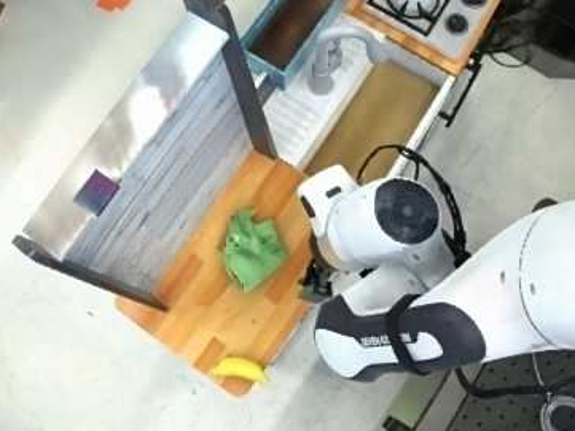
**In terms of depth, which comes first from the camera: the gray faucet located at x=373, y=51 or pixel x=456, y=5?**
the gray faucet located at x=373, y=51

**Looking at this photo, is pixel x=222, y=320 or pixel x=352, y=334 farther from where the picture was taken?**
pixel x=222, y=320

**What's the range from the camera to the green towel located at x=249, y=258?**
1.077 meters

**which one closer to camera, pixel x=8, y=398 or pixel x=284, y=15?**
pixel x=284, y=15

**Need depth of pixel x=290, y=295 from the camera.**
1.106 meters

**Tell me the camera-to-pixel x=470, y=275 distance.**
0.481 meters

